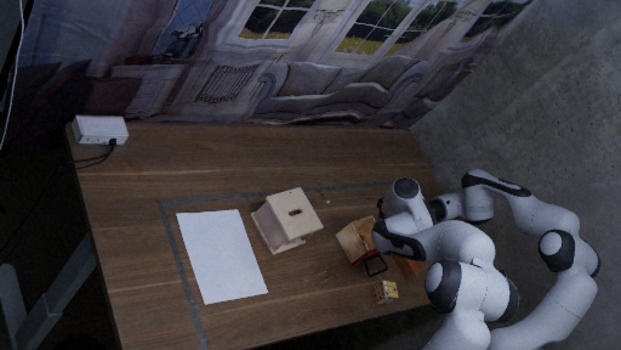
How far does the white box located at 95,131 sit from the wooden puzzle cube located at 383,292, in feet? Reply in plain English. -> My estimate is 3.3 feet.
Guess how far the wooden puzzle cube located at 383,292 is from the lens. (in feet) Reply in plain English. -> About 7.0 feet.
In terms of distance from the camera, does the drawer located at 360,246 exceed the white box located at 95,131? (yes/no) -> yes
Does the gap between the lens and the white paper located at 226,250 exceed 2.5 feet? (yes/no) -> yes
